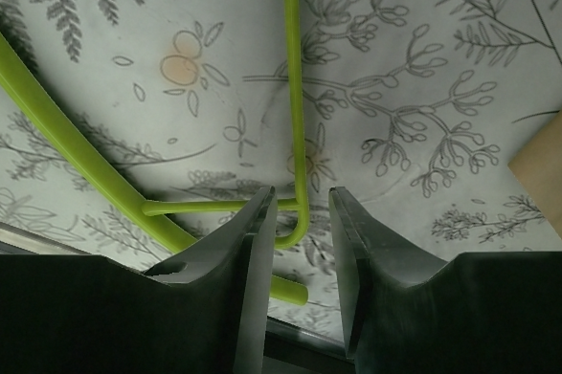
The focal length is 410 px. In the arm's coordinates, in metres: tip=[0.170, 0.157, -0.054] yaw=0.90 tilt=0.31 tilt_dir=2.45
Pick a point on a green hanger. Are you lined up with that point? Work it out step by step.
Green hanger: at (41, 112)
Where the gripper would land: (303, 163)
Error right in the picture: about -0.088 m
Error up in the picture: about 0.027 m
Picture right, in the arm's axes = (cos(yaw), sin(yaw)) = (cos(0.90), sin(0.90)) = (0.622, 0.783)
Picture up, in the arm's axes = (-sin(yaw), cos(yaw)) = (-0.783, 0.622)
Move = error right * picture right + error up * picture up = -0.088 * (0.622, 0.783) + 0.027 * (-0.783, 0.622) = (-0.076, -0.052) m
New position = tip + move = (0.170, 0.157) + (-0.076, -0.052) = (0.094, 0.105) m
Length of the move = sqrt((-0.076)^2 + (-0.052)^2) = 0.092 m
Lined up (within 0.02 m)? 0.092 >= 0.02, so no
